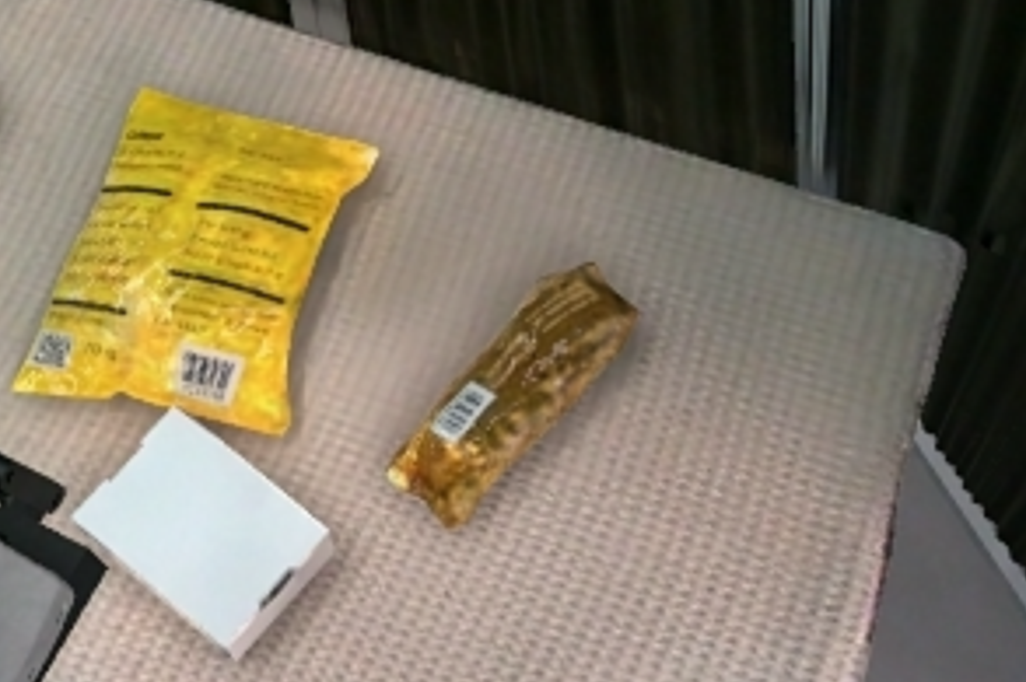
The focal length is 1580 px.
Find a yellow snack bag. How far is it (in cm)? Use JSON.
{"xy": [176, 323], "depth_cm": 100.3}
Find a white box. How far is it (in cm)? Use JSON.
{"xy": [197, 512], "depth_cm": 95.2}
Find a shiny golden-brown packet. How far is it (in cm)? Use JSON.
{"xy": [432, 463], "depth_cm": 96.3}
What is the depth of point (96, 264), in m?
1.026
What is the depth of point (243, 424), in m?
1.004
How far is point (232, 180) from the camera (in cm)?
105.6
